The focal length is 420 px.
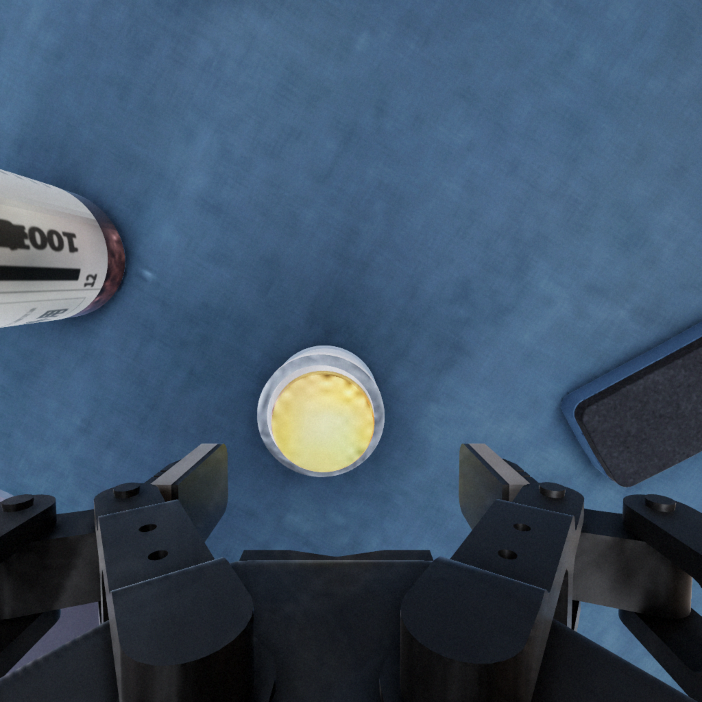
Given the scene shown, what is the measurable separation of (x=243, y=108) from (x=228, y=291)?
0.093 metres

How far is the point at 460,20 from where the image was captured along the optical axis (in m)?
0.208

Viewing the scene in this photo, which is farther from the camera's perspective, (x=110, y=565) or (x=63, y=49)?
(x=63, y=49)

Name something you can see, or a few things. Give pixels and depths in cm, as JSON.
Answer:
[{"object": "yellow round lid", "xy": [319, 419], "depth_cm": 19.4}, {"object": "black eraser", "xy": [661, 410], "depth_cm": 21.7}]

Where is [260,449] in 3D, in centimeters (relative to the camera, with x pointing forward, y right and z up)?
(24.5, -5.3, -5.7)

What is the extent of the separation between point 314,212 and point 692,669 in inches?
8.36

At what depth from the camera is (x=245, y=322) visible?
0.763 feet

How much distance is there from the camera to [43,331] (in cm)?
23.3

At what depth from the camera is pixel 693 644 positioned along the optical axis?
0.073m

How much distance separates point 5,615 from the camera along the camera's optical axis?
0.257 ft

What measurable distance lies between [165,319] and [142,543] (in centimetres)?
19.3

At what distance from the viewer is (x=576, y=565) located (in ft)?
0.273

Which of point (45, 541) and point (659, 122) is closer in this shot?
point (45, 541)

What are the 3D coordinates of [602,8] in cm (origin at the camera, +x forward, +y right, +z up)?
(20.7, 12.4, 16.8)

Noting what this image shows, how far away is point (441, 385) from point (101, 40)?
24.8 centimetres

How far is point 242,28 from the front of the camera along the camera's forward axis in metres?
0.208

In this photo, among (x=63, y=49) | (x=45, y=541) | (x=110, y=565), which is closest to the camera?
(x=110, y=565)

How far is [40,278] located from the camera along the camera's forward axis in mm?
166
